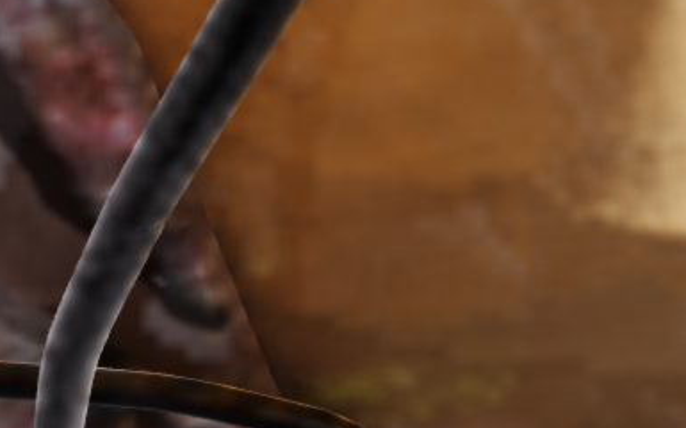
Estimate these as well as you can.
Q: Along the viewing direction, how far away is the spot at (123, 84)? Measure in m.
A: approximately 0.136 m
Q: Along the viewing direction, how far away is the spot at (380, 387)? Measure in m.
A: approximately 0.139 m
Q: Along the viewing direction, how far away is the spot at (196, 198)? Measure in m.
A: approximately 0.137 m
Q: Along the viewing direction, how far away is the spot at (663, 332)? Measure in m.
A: approximately 0.135 m
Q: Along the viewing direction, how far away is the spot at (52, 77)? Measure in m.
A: approximately 0.136 m
